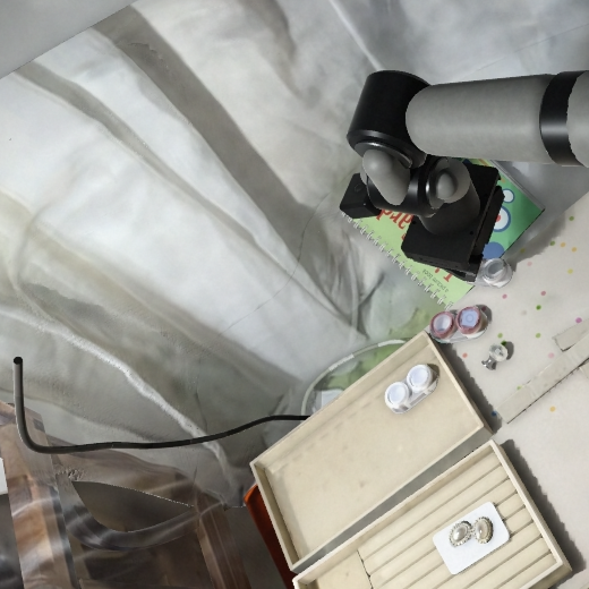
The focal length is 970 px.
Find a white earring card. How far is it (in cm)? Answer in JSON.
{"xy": [454, 544], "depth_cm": 82.7}
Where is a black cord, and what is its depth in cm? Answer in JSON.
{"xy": [18, 391], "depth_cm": 58.9}
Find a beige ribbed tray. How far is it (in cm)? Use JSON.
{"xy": [406, 545], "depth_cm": 85.6}
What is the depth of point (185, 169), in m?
0.950
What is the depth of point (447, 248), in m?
0.869
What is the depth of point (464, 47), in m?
1.079
